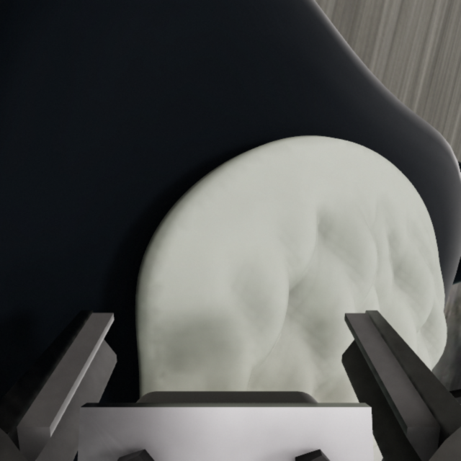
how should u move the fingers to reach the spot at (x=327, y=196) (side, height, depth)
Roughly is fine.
2 inches to the right; 1 inch up; 2 inches forward
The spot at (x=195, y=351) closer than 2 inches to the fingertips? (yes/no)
yes
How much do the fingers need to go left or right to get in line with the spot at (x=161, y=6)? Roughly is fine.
1 inch to the left
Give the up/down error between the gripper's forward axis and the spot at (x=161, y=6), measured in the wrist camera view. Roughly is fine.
5 inches up
